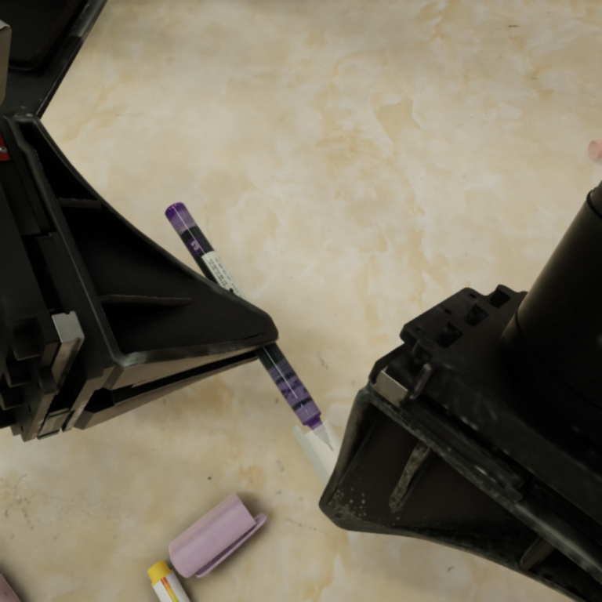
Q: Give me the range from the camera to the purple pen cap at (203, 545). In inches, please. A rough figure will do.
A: 10 in or so.
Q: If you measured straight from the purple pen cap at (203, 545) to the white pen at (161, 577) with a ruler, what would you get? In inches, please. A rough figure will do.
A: Somewhere around 1 in.
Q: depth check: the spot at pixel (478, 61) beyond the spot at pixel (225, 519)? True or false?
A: True
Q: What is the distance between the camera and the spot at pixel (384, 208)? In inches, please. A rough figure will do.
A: It's roughly 15 in from the lens.
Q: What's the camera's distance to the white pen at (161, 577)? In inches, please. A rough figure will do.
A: Looks like 11 in.
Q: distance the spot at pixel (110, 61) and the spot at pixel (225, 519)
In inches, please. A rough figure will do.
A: I'd say 13 in.
